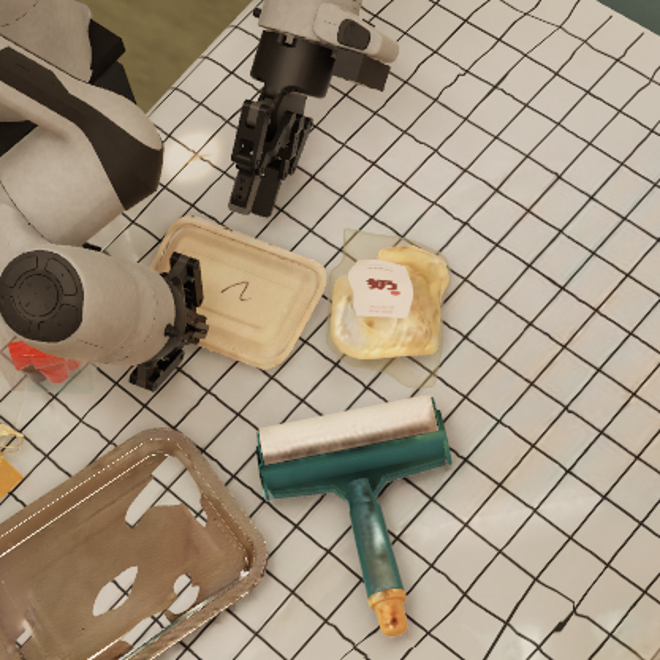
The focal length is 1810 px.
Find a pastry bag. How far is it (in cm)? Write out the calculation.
Pixel: (380, 320)
Edges: (327, 299), (442, 318)
Size in pixels = sqrt((442 - 327)**2 + (318 - 299)**2) = 117 px
Real size ~ 10.7 cm
Distance from the camera = focal length * real size / size in pixels = 1810 * 10.7 / 117 = 165.5 cm
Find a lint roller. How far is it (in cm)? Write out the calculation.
Pixel: (301, 453)
Edges: (344, 411), (389, 637)
Size in pixels = sqrt((389 - 344)**2 + (637 - 411)**2) = 230 px
Real size ~ 20.0 cm
Distance from the camera = focal length * real size / size in pixels = 1810 * 20.0 / 230 = 157.4 cm
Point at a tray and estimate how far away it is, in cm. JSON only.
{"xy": [35, 556], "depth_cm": 162.1}
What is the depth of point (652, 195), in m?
1.699
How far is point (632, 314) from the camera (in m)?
1.639
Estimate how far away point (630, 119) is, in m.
1.745
